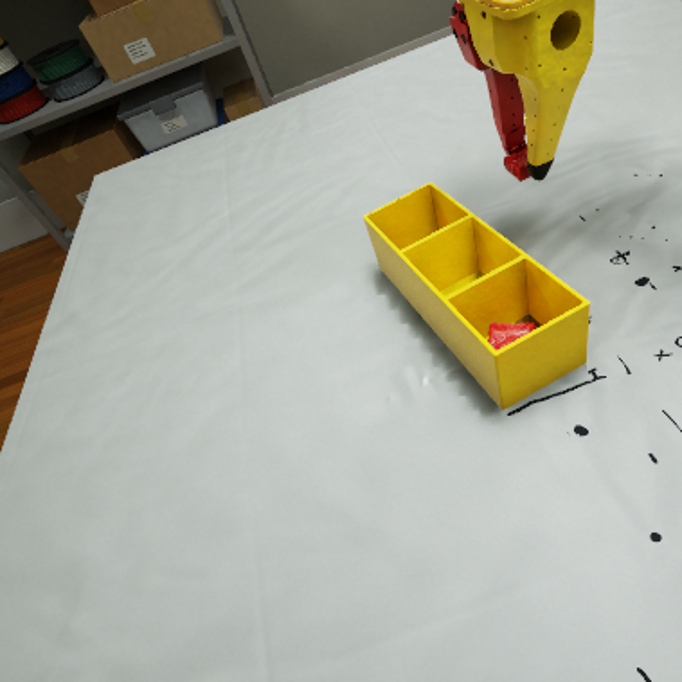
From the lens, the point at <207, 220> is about 0.463 m away.
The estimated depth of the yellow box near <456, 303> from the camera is 0.243 m.
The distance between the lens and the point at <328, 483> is 0.239 m.
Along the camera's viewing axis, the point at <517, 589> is 0.180 m out.
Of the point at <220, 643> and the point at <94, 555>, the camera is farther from the point at <94, 555>.
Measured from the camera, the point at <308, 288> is 0.348 m away.
